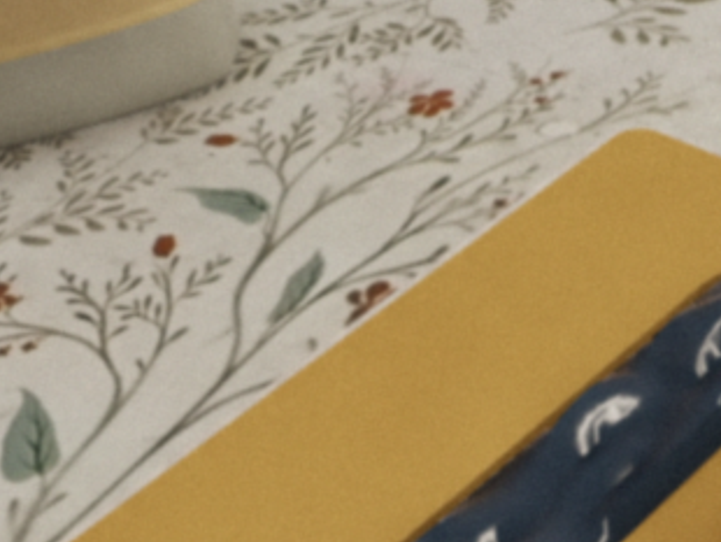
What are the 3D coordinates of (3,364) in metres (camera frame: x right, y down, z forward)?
(-0.091, 0.024, 0.365)

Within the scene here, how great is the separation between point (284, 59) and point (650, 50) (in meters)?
0.116

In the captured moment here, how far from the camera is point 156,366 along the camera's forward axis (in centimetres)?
35.4

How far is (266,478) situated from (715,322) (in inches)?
3.08

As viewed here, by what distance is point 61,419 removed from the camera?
345mm

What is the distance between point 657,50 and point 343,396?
0.226 m

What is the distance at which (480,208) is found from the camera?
1.250 feet

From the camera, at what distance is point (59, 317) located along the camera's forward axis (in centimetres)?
37.6

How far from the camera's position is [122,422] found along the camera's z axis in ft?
1.116

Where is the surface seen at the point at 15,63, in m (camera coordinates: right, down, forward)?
(-0.102, -0.061, 0.428)

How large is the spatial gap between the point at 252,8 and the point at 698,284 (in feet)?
0.912

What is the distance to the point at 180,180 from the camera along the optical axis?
417mm

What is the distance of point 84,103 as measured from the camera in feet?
1.446

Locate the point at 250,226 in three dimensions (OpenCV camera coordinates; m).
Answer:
(-0.030, -0.012, 0.393)

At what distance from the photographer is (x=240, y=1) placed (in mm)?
496

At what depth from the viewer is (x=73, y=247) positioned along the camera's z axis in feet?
1.311
